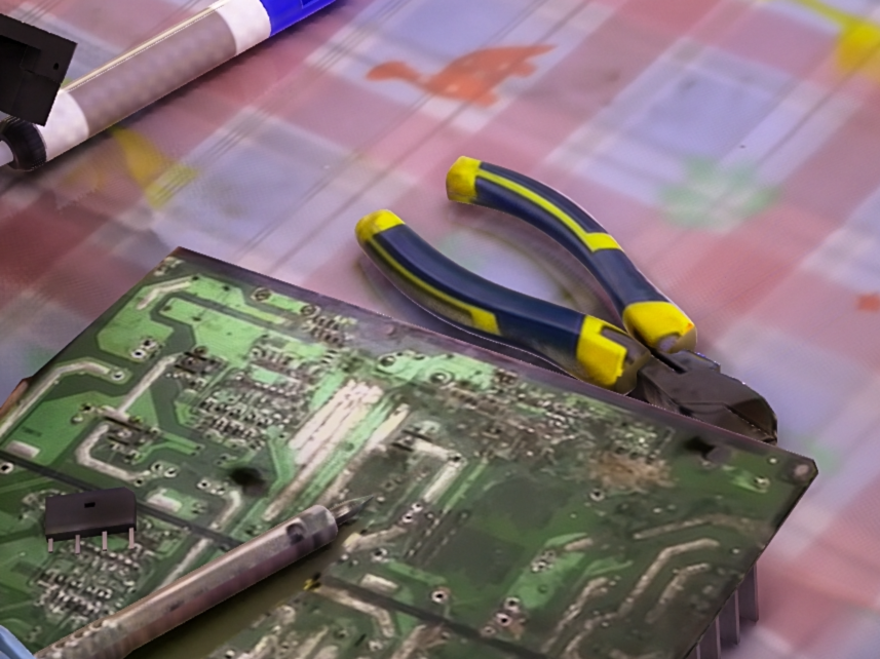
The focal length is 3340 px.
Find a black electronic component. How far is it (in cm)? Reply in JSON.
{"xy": [97, 520], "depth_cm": 92.6}
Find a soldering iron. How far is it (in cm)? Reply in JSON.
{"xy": [219, 579], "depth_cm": 89.2}
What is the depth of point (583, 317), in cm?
101.7
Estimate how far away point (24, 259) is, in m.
1.08
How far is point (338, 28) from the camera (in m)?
1.16
